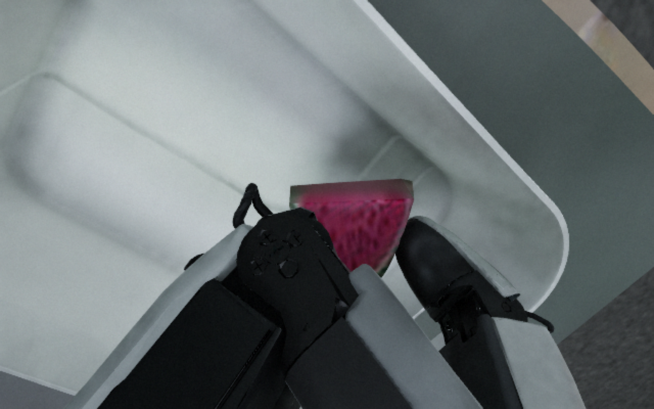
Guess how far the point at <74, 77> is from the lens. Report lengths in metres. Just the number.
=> 0.170
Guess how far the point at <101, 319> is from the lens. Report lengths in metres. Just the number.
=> 0.172
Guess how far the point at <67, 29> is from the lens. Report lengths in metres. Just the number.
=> 0.160
